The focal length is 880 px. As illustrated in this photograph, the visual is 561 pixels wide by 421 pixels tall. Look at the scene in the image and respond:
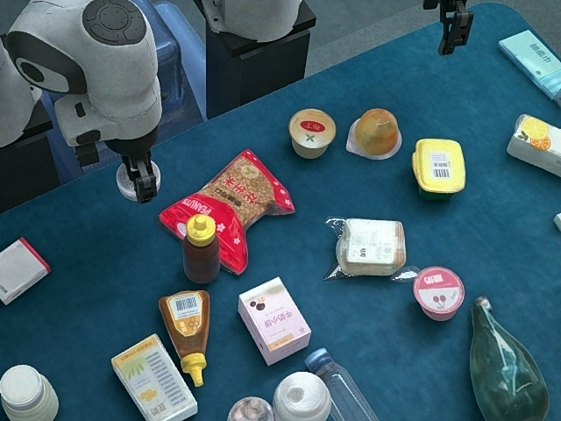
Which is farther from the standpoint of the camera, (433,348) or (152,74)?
(433,348)

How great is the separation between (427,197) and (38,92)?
656mm

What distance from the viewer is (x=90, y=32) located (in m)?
0.973

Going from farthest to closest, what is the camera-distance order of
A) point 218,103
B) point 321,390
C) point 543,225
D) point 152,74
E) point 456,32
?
point 218,103 > point 543,225 > point 456,32 > point 321,390 > point 152,74

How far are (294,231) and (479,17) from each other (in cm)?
57.9

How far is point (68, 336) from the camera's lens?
1.267 meters

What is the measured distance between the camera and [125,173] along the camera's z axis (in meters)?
1.269

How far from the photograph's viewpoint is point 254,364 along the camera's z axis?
126.5cm

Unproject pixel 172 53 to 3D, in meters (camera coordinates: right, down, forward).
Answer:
(-0.186, -0.270, 1.515)

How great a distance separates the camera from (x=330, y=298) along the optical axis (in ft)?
4.346

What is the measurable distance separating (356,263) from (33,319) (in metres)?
0.478

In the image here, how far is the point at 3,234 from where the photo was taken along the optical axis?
1.340 meters

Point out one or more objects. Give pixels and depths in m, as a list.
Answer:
- orange jelly cup (380, 138): 1.426 m
- bread (382, 250): 1.324 m
- white carton (533, 150): 1.436 m
- dark green glass bottle (518, 384): 1.177 m
- pink round lidded cup (443, 293): 1.278 m
- red snack bag (253, 192): 1.370 m

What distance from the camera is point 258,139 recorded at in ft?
4.788

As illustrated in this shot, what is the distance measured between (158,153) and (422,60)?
0.503 m

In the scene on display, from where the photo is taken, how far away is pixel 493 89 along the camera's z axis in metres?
1.546

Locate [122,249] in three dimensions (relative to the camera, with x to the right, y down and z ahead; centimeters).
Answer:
(-24.1, 5.9, 134.1)

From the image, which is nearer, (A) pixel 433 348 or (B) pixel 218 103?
(A) pixel 433 348
